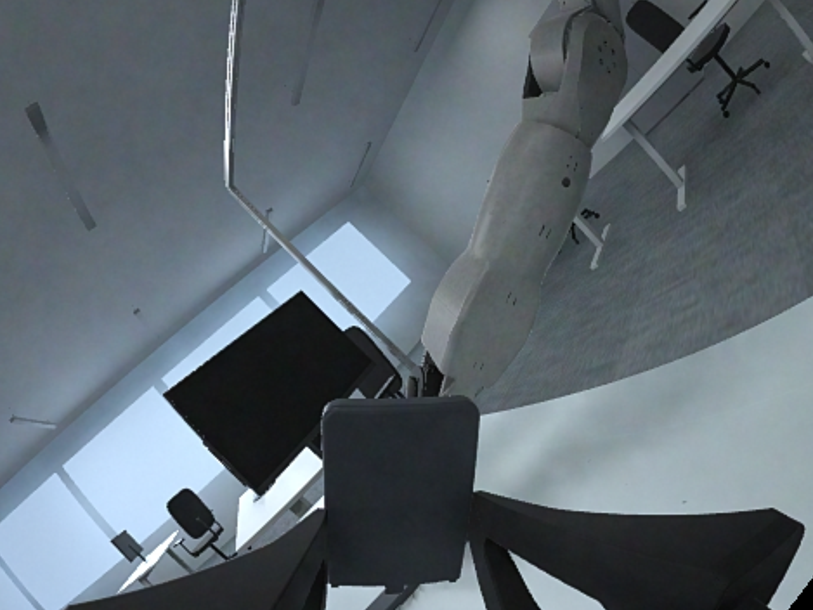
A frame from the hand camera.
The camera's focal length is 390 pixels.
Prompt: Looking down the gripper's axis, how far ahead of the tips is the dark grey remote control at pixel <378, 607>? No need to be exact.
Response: 24cm

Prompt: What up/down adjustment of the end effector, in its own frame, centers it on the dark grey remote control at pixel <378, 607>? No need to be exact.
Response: 31cm down

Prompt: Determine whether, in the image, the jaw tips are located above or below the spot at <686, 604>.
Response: above

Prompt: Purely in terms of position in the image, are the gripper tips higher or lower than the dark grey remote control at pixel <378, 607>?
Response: higher

